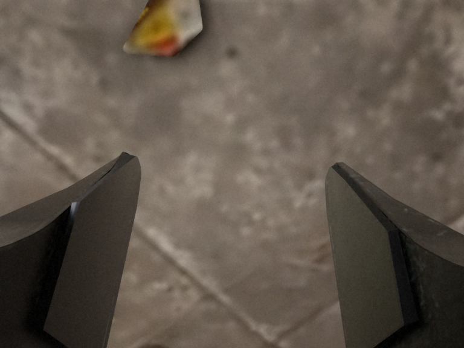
Is the gripper to the left of the small yellow scrap in the image? Write 1 for yes and 0 for no. 0
left/right distance from the fingertips to the spot at pixel (162, 36) The side offset from the fingertips to the spot at pixel (162, 36) works out to 3.2 cm left.
After going 10 cm forward, am I still short of the small yellow scrap? Write 1 for yes and 0 for no. 0
how far do I still have to push forward to be even with the spot at pixel (184, 32) Depth-wise, along the approach, the spot at pixel (184, 32) lies in front of the fingers by 6.5 cm.
